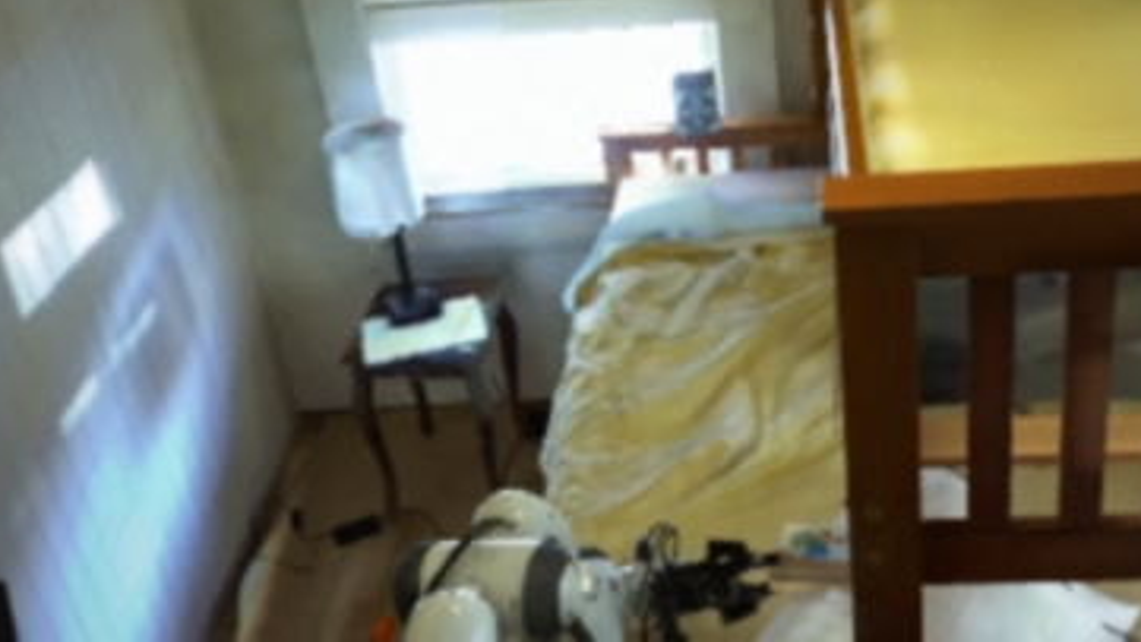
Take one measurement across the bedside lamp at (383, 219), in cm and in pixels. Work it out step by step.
True span ≈ 21.0 cm
Opposite edges: (341, 230), (422, 210)
Span in pixels = √((422 − 341)² + (230 − 210)²) = 83 px
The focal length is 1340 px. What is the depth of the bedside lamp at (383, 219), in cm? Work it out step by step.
Depth = focal length × true span ÷ span in pixels = 1340 × 21.0 ÷ 83 = 339.0 cm
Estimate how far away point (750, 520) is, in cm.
232.9
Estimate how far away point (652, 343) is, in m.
2.78
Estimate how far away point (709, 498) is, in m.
2.36
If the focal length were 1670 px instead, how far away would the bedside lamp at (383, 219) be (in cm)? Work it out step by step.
Depth = focal length × true span ÷ span in pixels = 1670 × 21.0 ÷ 83 = 422.5 cm
